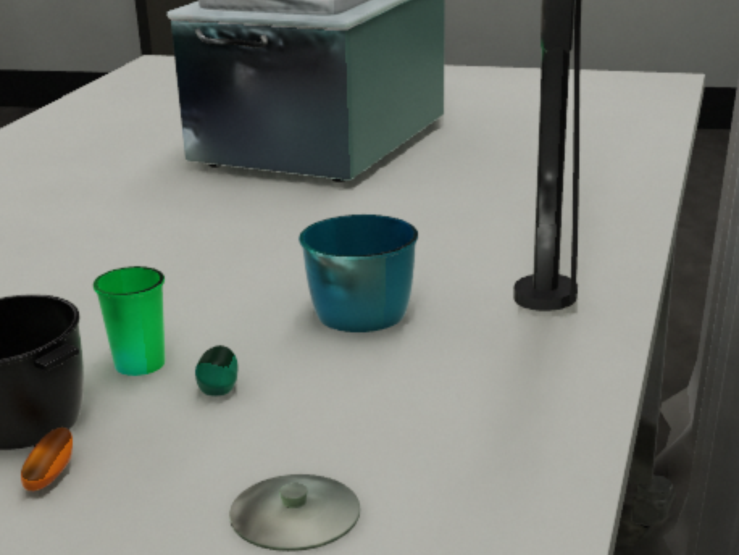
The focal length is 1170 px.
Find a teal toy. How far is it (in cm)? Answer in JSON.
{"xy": [221, 378], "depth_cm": 96.0}
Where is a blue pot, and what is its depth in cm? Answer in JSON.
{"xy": [363, 286], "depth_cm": 103.6}
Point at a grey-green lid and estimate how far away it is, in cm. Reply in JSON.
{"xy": [304, 499], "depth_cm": 80.8}
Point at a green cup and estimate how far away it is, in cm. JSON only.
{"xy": [126, 325], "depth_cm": 98.3}
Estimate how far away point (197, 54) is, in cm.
142.8
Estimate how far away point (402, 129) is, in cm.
152.4
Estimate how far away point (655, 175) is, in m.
1.419
